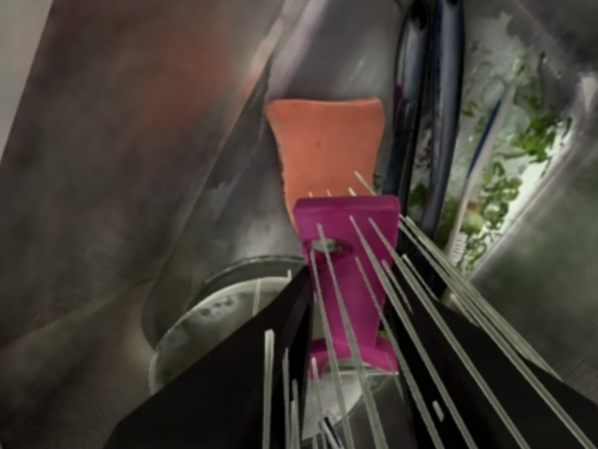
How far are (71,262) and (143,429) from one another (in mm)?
112

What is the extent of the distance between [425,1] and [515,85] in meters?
0.098

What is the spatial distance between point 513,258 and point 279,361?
0.903 feet

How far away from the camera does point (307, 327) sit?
102mm

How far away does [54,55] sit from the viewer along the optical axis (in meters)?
0.072

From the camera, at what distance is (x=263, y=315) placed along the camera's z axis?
0.076m

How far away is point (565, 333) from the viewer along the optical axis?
171 mm

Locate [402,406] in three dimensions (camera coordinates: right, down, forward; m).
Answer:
(0.122, 0.198, 0.286)

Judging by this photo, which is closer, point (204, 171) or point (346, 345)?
point (346, 345)

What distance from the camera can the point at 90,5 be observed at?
0.235 ft

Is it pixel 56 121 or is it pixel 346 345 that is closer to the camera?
pixel 56 121

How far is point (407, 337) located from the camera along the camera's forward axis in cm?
9.2

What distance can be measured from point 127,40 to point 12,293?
0.295ft

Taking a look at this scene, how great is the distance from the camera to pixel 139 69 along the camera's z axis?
100mm

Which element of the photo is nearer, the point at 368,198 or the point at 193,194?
the point at 368,198

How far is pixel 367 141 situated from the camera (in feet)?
0.671

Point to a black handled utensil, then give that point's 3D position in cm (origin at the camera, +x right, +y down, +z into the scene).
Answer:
[406, 130], at (8.6, -7.1, 19.2)

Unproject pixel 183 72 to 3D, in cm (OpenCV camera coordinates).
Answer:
(-4.4, -6.4, 12.5)
